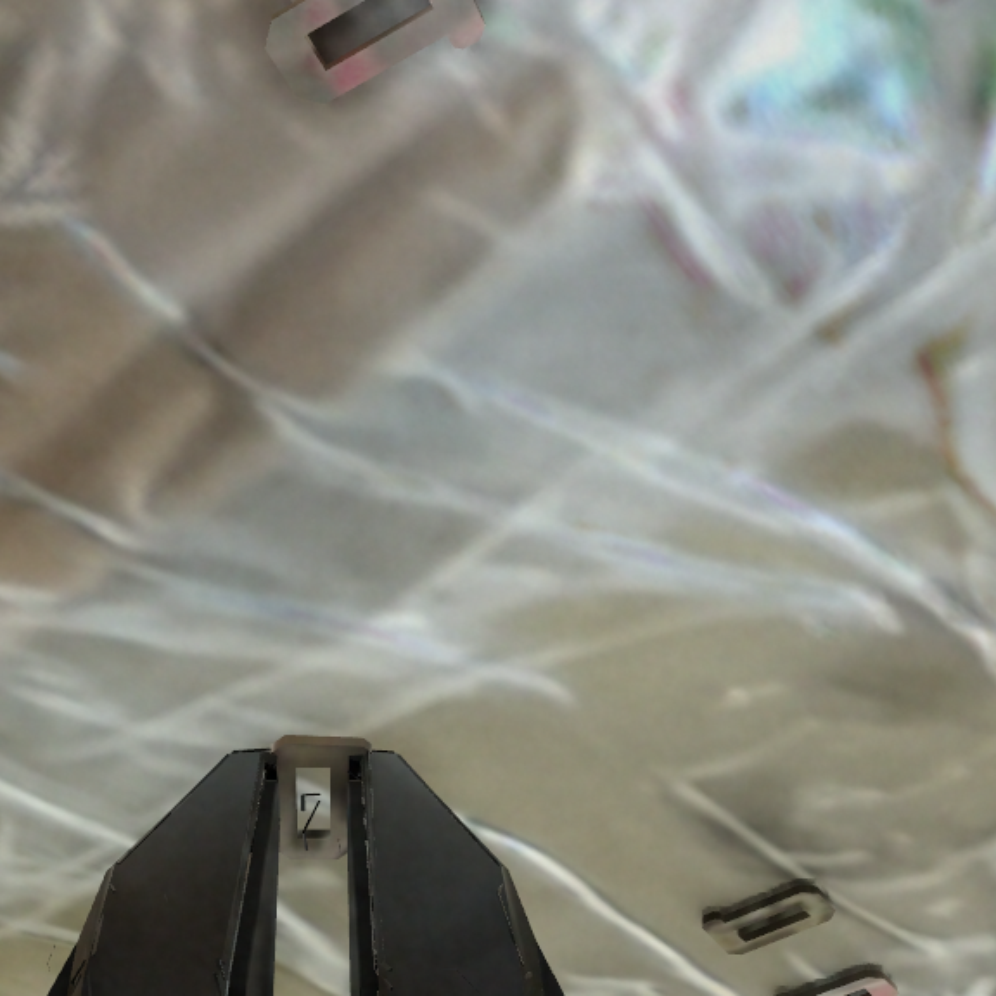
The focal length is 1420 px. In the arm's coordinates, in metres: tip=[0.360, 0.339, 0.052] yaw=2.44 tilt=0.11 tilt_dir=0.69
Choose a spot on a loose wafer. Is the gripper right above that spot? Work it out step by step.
Loose wafer: pixel (467, 19)
Spot straight below the gripper: (320, 615)
Error right in the picture ≈ 0.008 m
Error up in the picture ≈ 0.049 m
Picture right, in the arm's axes = (cos(yaw), sin(yaw)) = (cos(2.44), sin(2.44)) = (-0.764, 0.645)
Picture up, in the arm's axes = (-sin(yaw), cos(yaw)) = (-0.645, -0.764)
Move = error right · picture right + error up · picture up = 0.008 · (-0.764, 0.645) + 0.049 · (-0.645, -0.764) = (-0.038, -0.032) m
Target = tip + move = (0.360, 0.339) + (-0.038, -0.032) = (0.322, 0.307) m
Distance to move = √((-0.038)² + (-0.032)²) = 0.050 m
Lined up (within 0.02 m)? 0.050 ≥ 0.02, so no
